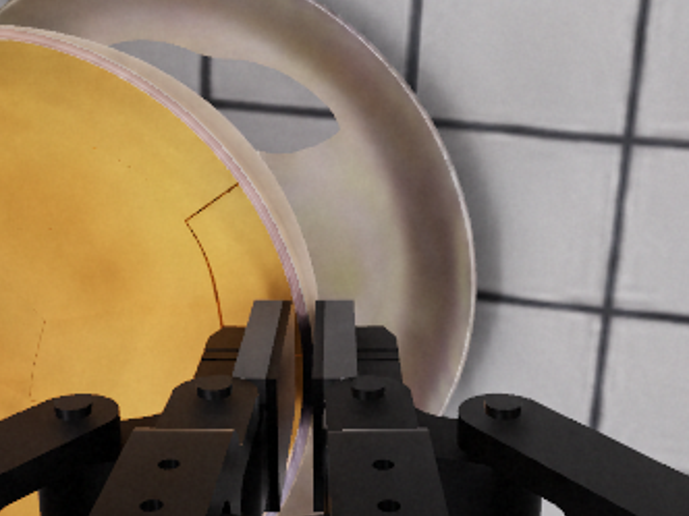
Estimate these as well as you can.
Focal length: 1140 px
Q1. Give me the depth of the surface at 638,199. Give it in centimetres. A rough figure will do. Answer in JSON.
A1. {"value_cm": 24}

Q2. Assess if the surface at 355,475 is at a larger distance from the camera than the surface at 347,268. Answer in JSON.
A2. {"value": false}

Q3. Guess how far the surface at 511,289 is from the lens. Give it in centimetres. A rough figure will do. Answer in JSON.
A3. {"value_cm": 25}

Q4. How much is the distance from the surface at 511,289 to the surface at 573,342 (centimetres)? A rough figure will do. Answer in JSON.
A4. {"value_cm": 2}

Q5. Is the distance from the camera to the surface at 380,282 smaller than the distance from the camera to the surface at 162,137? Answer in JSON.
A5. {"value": false}

